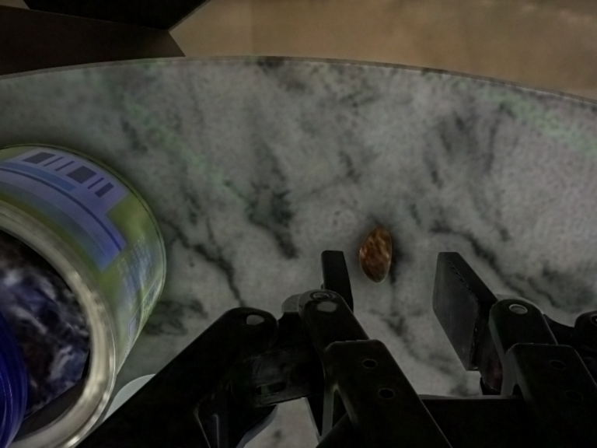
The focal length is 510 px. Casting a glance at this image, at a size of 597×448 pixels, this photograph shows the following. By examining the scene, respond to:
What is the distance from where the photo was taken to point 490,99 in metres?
0.17

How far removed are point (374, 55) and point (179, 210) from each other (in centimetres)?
76.7

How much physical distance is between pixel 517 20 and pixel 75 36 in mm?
732

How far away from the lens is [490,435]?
0.284 feet

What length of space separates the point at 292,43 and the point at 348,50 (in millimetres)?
97

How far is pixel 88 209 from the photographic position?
0.15m

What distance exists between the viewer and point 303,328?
0.409ft

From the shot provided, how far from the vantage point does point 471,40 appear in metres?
0.87

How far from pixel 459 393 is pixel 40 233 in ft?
0.56

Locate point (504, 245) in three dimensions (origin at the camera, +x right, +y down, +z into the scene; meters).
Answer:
(0.077, 0.008, 0.188)

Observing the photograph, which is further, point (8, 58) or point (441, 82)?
point (8, 58)

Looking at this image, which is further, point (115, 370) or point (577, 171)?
point (577, 171)

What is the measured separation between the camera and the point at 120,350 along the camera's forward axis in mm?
142

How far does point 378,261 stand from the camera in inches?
7.11

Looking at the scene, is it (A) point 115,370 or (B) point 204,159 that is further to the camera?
(B) point 204,159

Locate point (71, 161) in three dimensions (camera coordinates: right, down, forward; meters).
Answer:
(-0.074, -0.020, 0.165)

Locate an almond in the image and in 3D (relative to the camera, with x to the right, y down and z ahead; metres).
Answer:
[371,250], at (0.026, 0.009, 0.180)

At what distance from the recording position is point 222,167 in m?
0.18
